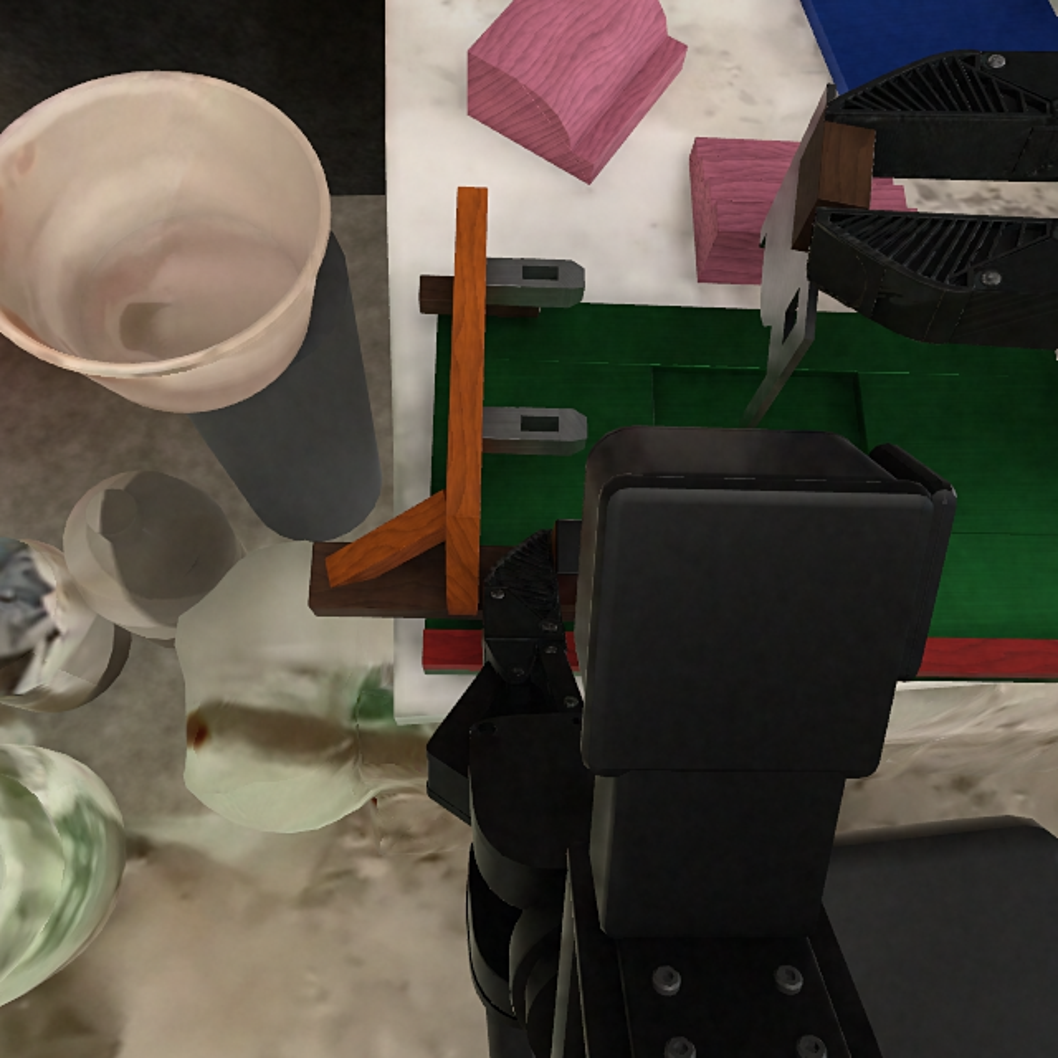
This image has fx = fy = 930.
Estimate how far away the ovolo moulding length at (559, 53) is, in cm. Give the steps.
Actual size ~ 8.1 cm
Edge pixels: (504, 10), (641, 119)
Apparent size = sqrt((641 - 504)**2 + (119 - 10)**2) = 175 px
Depth = focal length * actual size / apparent size = 930 * 8.1 / 175 = 43.0 cm
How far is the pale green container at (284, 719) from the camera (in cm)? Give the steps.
Actual size ~ 29.2 cm
Edge pixels: (284, 542), (284, 832)
Apparent size = 832 - 542 = 290 px
Depth = focal length * actual size / apparent size = 930 * 29.2 / 290 = 93.6 cm
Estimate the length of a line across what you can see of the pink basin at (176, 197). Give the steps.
Actual size ~ 26.7 cm
Edge pixels: (165, 71), (165, 411)
Apparent size = 411 - 71 = 340 px
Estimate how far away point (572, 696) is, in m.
0.25
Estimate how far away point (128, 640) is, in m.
1.15
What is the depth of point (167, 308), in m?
0.80
